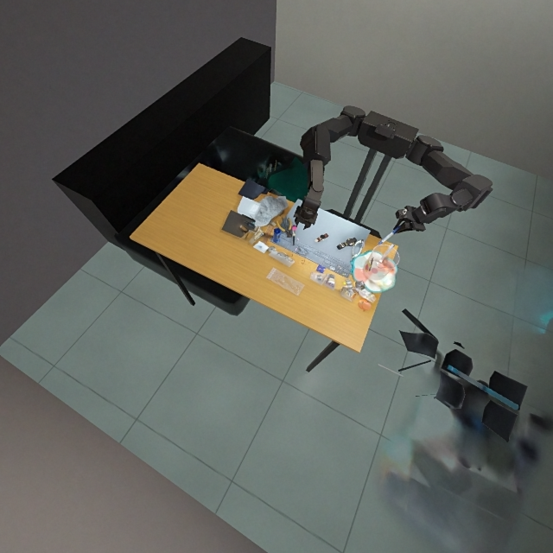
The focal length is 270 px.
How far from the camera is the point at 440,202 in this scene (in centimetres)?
92.4

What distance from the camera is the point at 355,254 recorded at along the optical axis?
1340 mm

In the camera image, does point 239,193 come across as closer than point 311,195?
No

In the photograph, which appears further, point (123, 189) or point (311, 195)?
point (123, 189)

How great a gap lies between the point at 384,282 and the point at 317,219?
47.7 cm

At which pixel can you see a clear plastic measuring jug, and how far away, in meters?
[383, 251], 1.266 meters

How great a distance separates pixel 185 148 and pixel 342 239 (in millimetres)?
1814

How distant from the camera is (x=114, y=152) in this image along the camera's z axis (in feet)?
6.730

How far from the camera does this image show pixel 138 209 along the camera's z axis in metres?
2.250

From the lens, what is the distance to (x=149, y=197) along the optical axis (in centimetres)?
229.1

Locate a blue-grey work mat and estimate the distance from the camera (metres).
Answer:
(333, 224), 1.445 metres

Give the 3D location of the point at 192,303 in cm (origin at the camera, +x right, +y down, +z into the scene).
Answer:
(-71.9, 23.2, 229.0)

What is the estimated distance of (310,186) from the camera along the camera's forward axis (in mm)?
1167

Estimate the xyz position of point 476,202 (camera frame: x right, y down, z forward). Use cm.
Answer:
(81.7, -30.2, 109.6)

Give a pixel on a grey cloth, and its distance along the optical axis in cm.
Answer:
[270,210], 145.6 cm

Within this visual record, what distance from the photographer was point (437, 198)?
93.1cm

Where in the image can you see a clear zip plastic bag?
(273, 274)

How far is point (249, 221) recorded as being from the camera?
4.512 ft

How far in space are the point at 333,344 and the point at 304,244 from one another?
0.518 meters

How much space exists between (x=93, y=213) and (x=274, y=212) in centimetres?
153.8

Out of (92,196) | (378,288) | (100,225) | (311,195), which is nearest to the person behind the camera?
(311,195)
